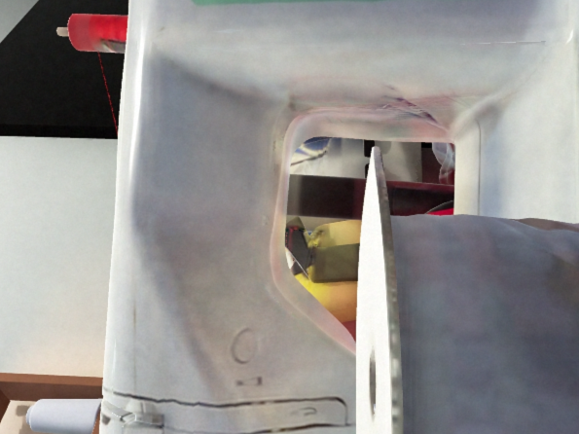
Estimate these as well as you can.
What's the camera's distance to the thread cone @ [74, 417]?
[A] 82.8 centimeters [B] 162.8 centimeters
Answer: [A] 82.8 centimeters
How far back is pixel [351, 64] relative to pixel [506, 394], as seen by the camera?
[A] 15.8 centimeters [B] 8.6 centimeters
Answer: [A] 15.8 centimeters
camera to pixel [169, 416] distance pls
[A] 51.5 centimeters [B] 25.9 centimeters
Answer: [B] 25.9 centimeters
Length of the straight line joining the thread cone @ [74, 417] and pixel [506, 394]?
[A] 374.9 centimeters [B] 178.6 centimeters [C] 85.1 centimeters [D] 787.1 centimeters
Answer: [C] 85.1 centimeters
